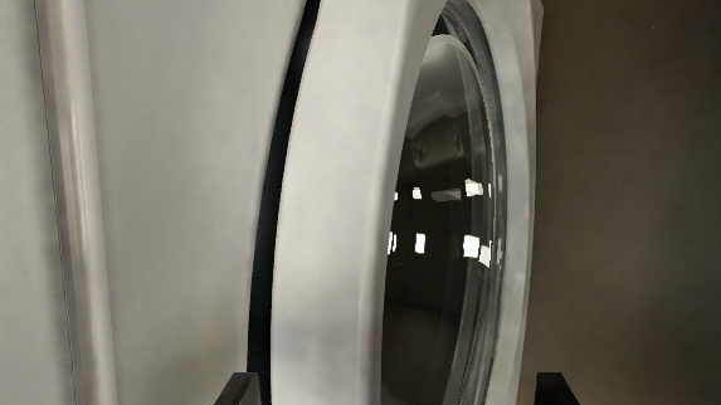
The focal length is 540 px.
Do we move right or left to line up with the washer door near (427, 179)? right
In the direction the fingers point, how far is the spot at (500, 360) ahead of the jaws? In mm, please. 379 mm
How far is the washer door near (427, 179) in front of your fingers, counting only the gripper's forward direction? In mm, please. 394 mm
